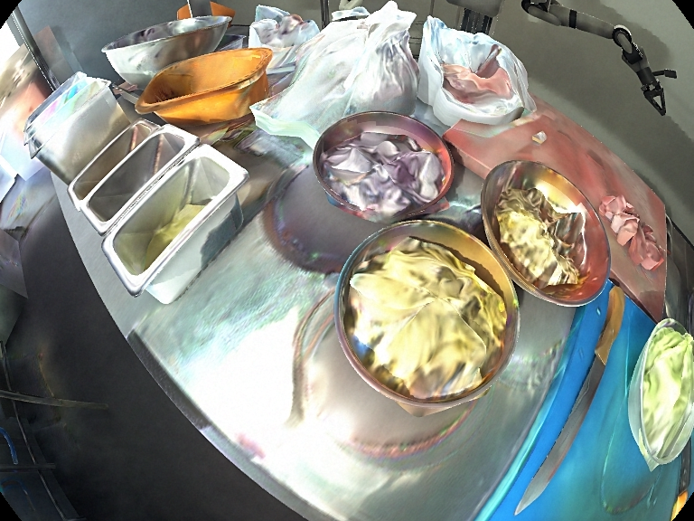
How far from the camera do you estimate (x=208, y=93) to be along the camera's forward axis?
1.105 feet

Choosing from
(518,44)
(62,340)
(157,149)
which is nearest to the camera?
(157,149)

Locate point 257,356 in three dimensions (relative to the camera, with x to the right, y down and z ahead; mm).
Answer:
(-88, 95, 263)

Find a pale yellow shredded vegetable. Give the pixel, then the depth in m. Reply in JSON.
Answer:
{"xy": [405, 328], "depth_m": 0.218}

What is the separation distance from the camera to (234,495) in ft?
2.52

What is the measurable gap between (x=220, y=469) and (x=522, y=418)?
1.09 meters

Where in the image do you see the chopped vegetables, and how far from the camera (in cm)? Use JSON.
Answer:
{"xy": [549, 256], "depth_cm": 24.0}

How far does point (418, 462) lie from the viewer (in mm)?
216

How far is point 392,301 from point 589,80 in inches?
91.87

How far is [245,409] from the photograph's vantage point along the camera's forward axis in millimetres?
240

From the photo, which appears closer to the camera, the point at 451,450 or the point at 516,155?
the point at 451,450

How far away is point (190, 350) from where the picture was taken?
0.26m

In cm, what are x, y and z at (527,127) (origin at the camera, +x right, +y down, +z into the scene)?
(30.3, -22.2, 38.1)

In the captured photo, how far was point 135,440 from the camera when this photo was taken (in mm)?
829

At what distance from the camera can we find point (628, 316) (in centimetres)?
24.0

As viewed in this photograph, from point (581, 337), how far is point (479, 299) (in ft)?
0.50

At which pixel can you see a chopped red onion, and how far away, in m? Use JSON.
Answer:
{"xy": [358, 165], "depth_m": 0.307}

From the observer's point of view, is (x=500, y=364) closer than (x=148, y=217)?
Yes

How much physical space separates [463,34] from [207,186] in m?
0.53

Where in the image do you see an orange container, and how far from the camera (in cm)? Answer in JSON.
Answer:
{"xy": [211, 100], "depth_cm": 36.3}

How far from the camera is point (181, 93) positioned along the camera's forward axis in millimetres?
450
